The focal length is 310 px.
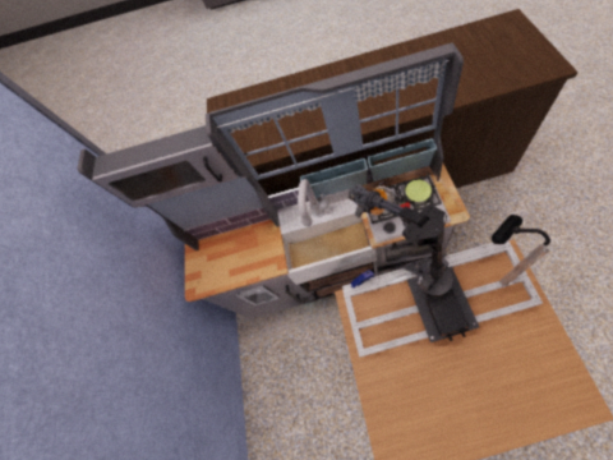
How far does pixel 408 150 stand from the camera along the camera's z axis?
1.08 metres

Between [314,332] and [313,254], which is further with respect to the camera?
[314,332]

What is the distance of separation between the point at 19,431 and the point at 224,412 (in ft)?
2.54

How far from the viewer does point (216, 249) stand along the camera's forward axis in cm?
129.3

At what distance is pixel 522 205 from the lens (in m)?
1.53

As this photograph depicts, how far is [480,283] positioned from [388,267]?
1.629 feet

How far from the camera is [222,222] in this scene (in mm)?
1252

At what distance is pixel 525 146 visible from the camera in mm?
1417

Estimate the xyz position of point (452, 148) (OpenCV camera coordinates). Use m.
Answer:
(0.707, -0.389, 1.346)

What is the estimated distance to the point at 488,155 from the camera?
1435mm

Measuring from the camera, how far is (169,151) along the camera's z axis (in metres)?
0.86

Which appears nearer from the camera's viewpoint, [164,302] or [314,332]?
[164,302]

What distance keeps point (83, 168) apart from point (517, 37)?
163.3 centimetres

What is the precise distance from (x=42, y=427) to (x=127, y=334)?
0.28m

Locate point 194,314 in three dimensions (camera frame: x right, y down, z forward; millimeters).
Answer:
(-414, 329, 1331)

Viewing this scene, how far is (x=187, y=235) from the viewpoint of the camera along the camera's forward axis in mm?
1259

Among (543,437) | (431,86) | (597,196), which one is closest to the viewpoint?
(543,437)

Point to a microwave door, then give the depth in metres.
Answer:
(157, 187), 0.954 metres
